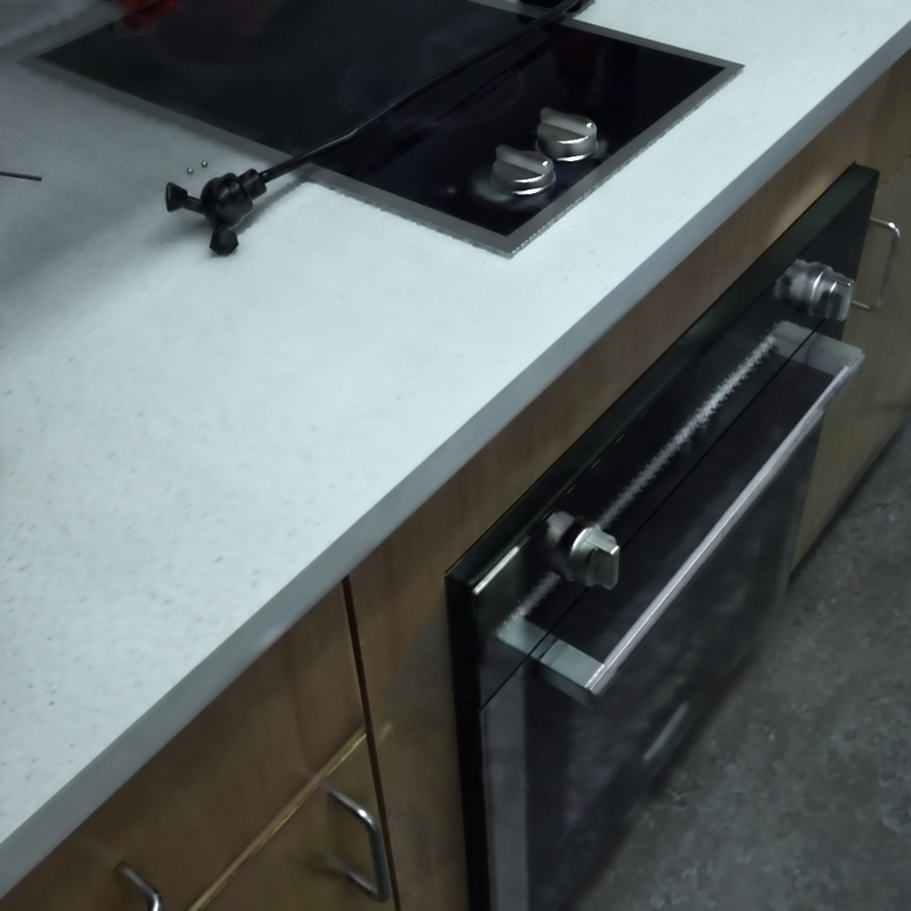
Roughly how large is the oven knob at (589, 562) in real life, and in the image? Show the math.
Real span ~ 4.3 cm
Edge pixels: (584, 584), (600, 526)
Span in pixels = sqrt((600 - 584)**2 + (584 - 526)**2) = 60 px
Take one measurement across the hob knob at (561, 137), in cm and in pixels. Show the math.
Real span ~ 4.3 cm
Edge pixels: (537, 132), (597, 145)
Span in pixels = sqrt((597 - 537)**2 + (145 - 132)**2) = 61 px
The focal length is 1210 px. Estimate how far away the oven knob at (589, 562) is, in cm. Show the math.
Depth = focal length * real span / span in pixels = 1210 * 4.3 / 60 = 86.7 cm
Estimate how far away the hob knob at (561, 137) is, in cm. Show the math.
Depth = focal length * real span / span in pixels = 1210 * 4.3 / 61 = 85.3 cm
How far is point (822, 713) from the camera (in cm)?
151.9
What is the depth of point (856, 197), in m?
1.044
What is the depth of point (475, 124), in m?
0.876
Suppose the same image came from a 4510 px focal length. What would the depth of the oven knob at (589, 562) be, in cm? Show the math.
Depth = focal length * real span / span in pixels = 4510 * 4.3 / 60 = 323.2 cm
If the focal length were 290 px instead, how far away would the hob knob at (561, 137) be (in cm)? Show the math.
Depth = focal length * real span / span in pixels = 290 * 4.3 / 61 = 20.4 cm
